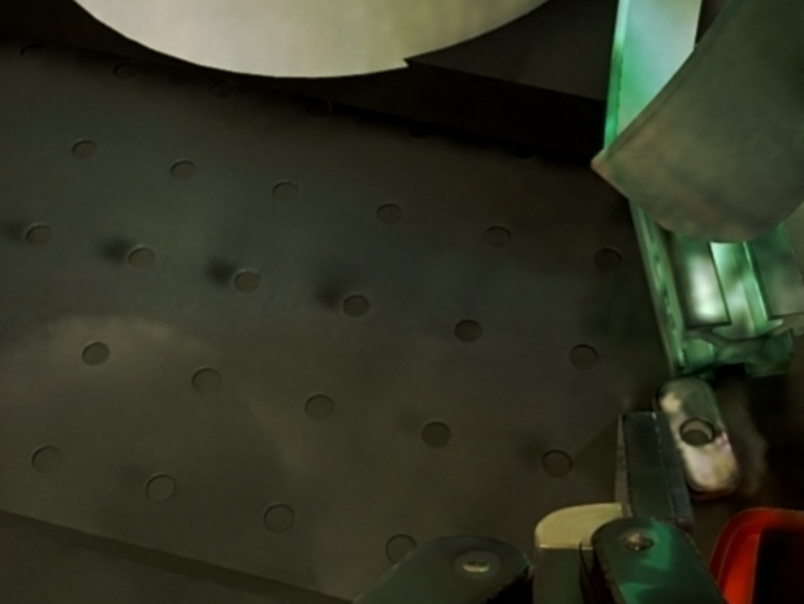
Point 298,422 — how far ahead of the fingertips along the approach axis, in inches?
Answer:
2.2 in.
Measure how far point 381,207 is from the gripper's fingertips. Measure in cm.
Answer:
12.2 cm.
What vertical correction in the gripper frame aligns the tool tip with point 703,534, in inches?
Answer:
1.3 in down.
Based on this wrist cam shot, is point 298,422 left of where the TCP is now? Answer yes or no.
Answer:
Yes.
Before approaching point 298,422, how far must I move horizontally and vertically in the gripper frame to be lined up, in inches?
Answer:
3.3 in to the left, 0.7 in down.
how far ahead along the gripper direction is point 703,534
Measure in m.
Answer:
0.039 m.
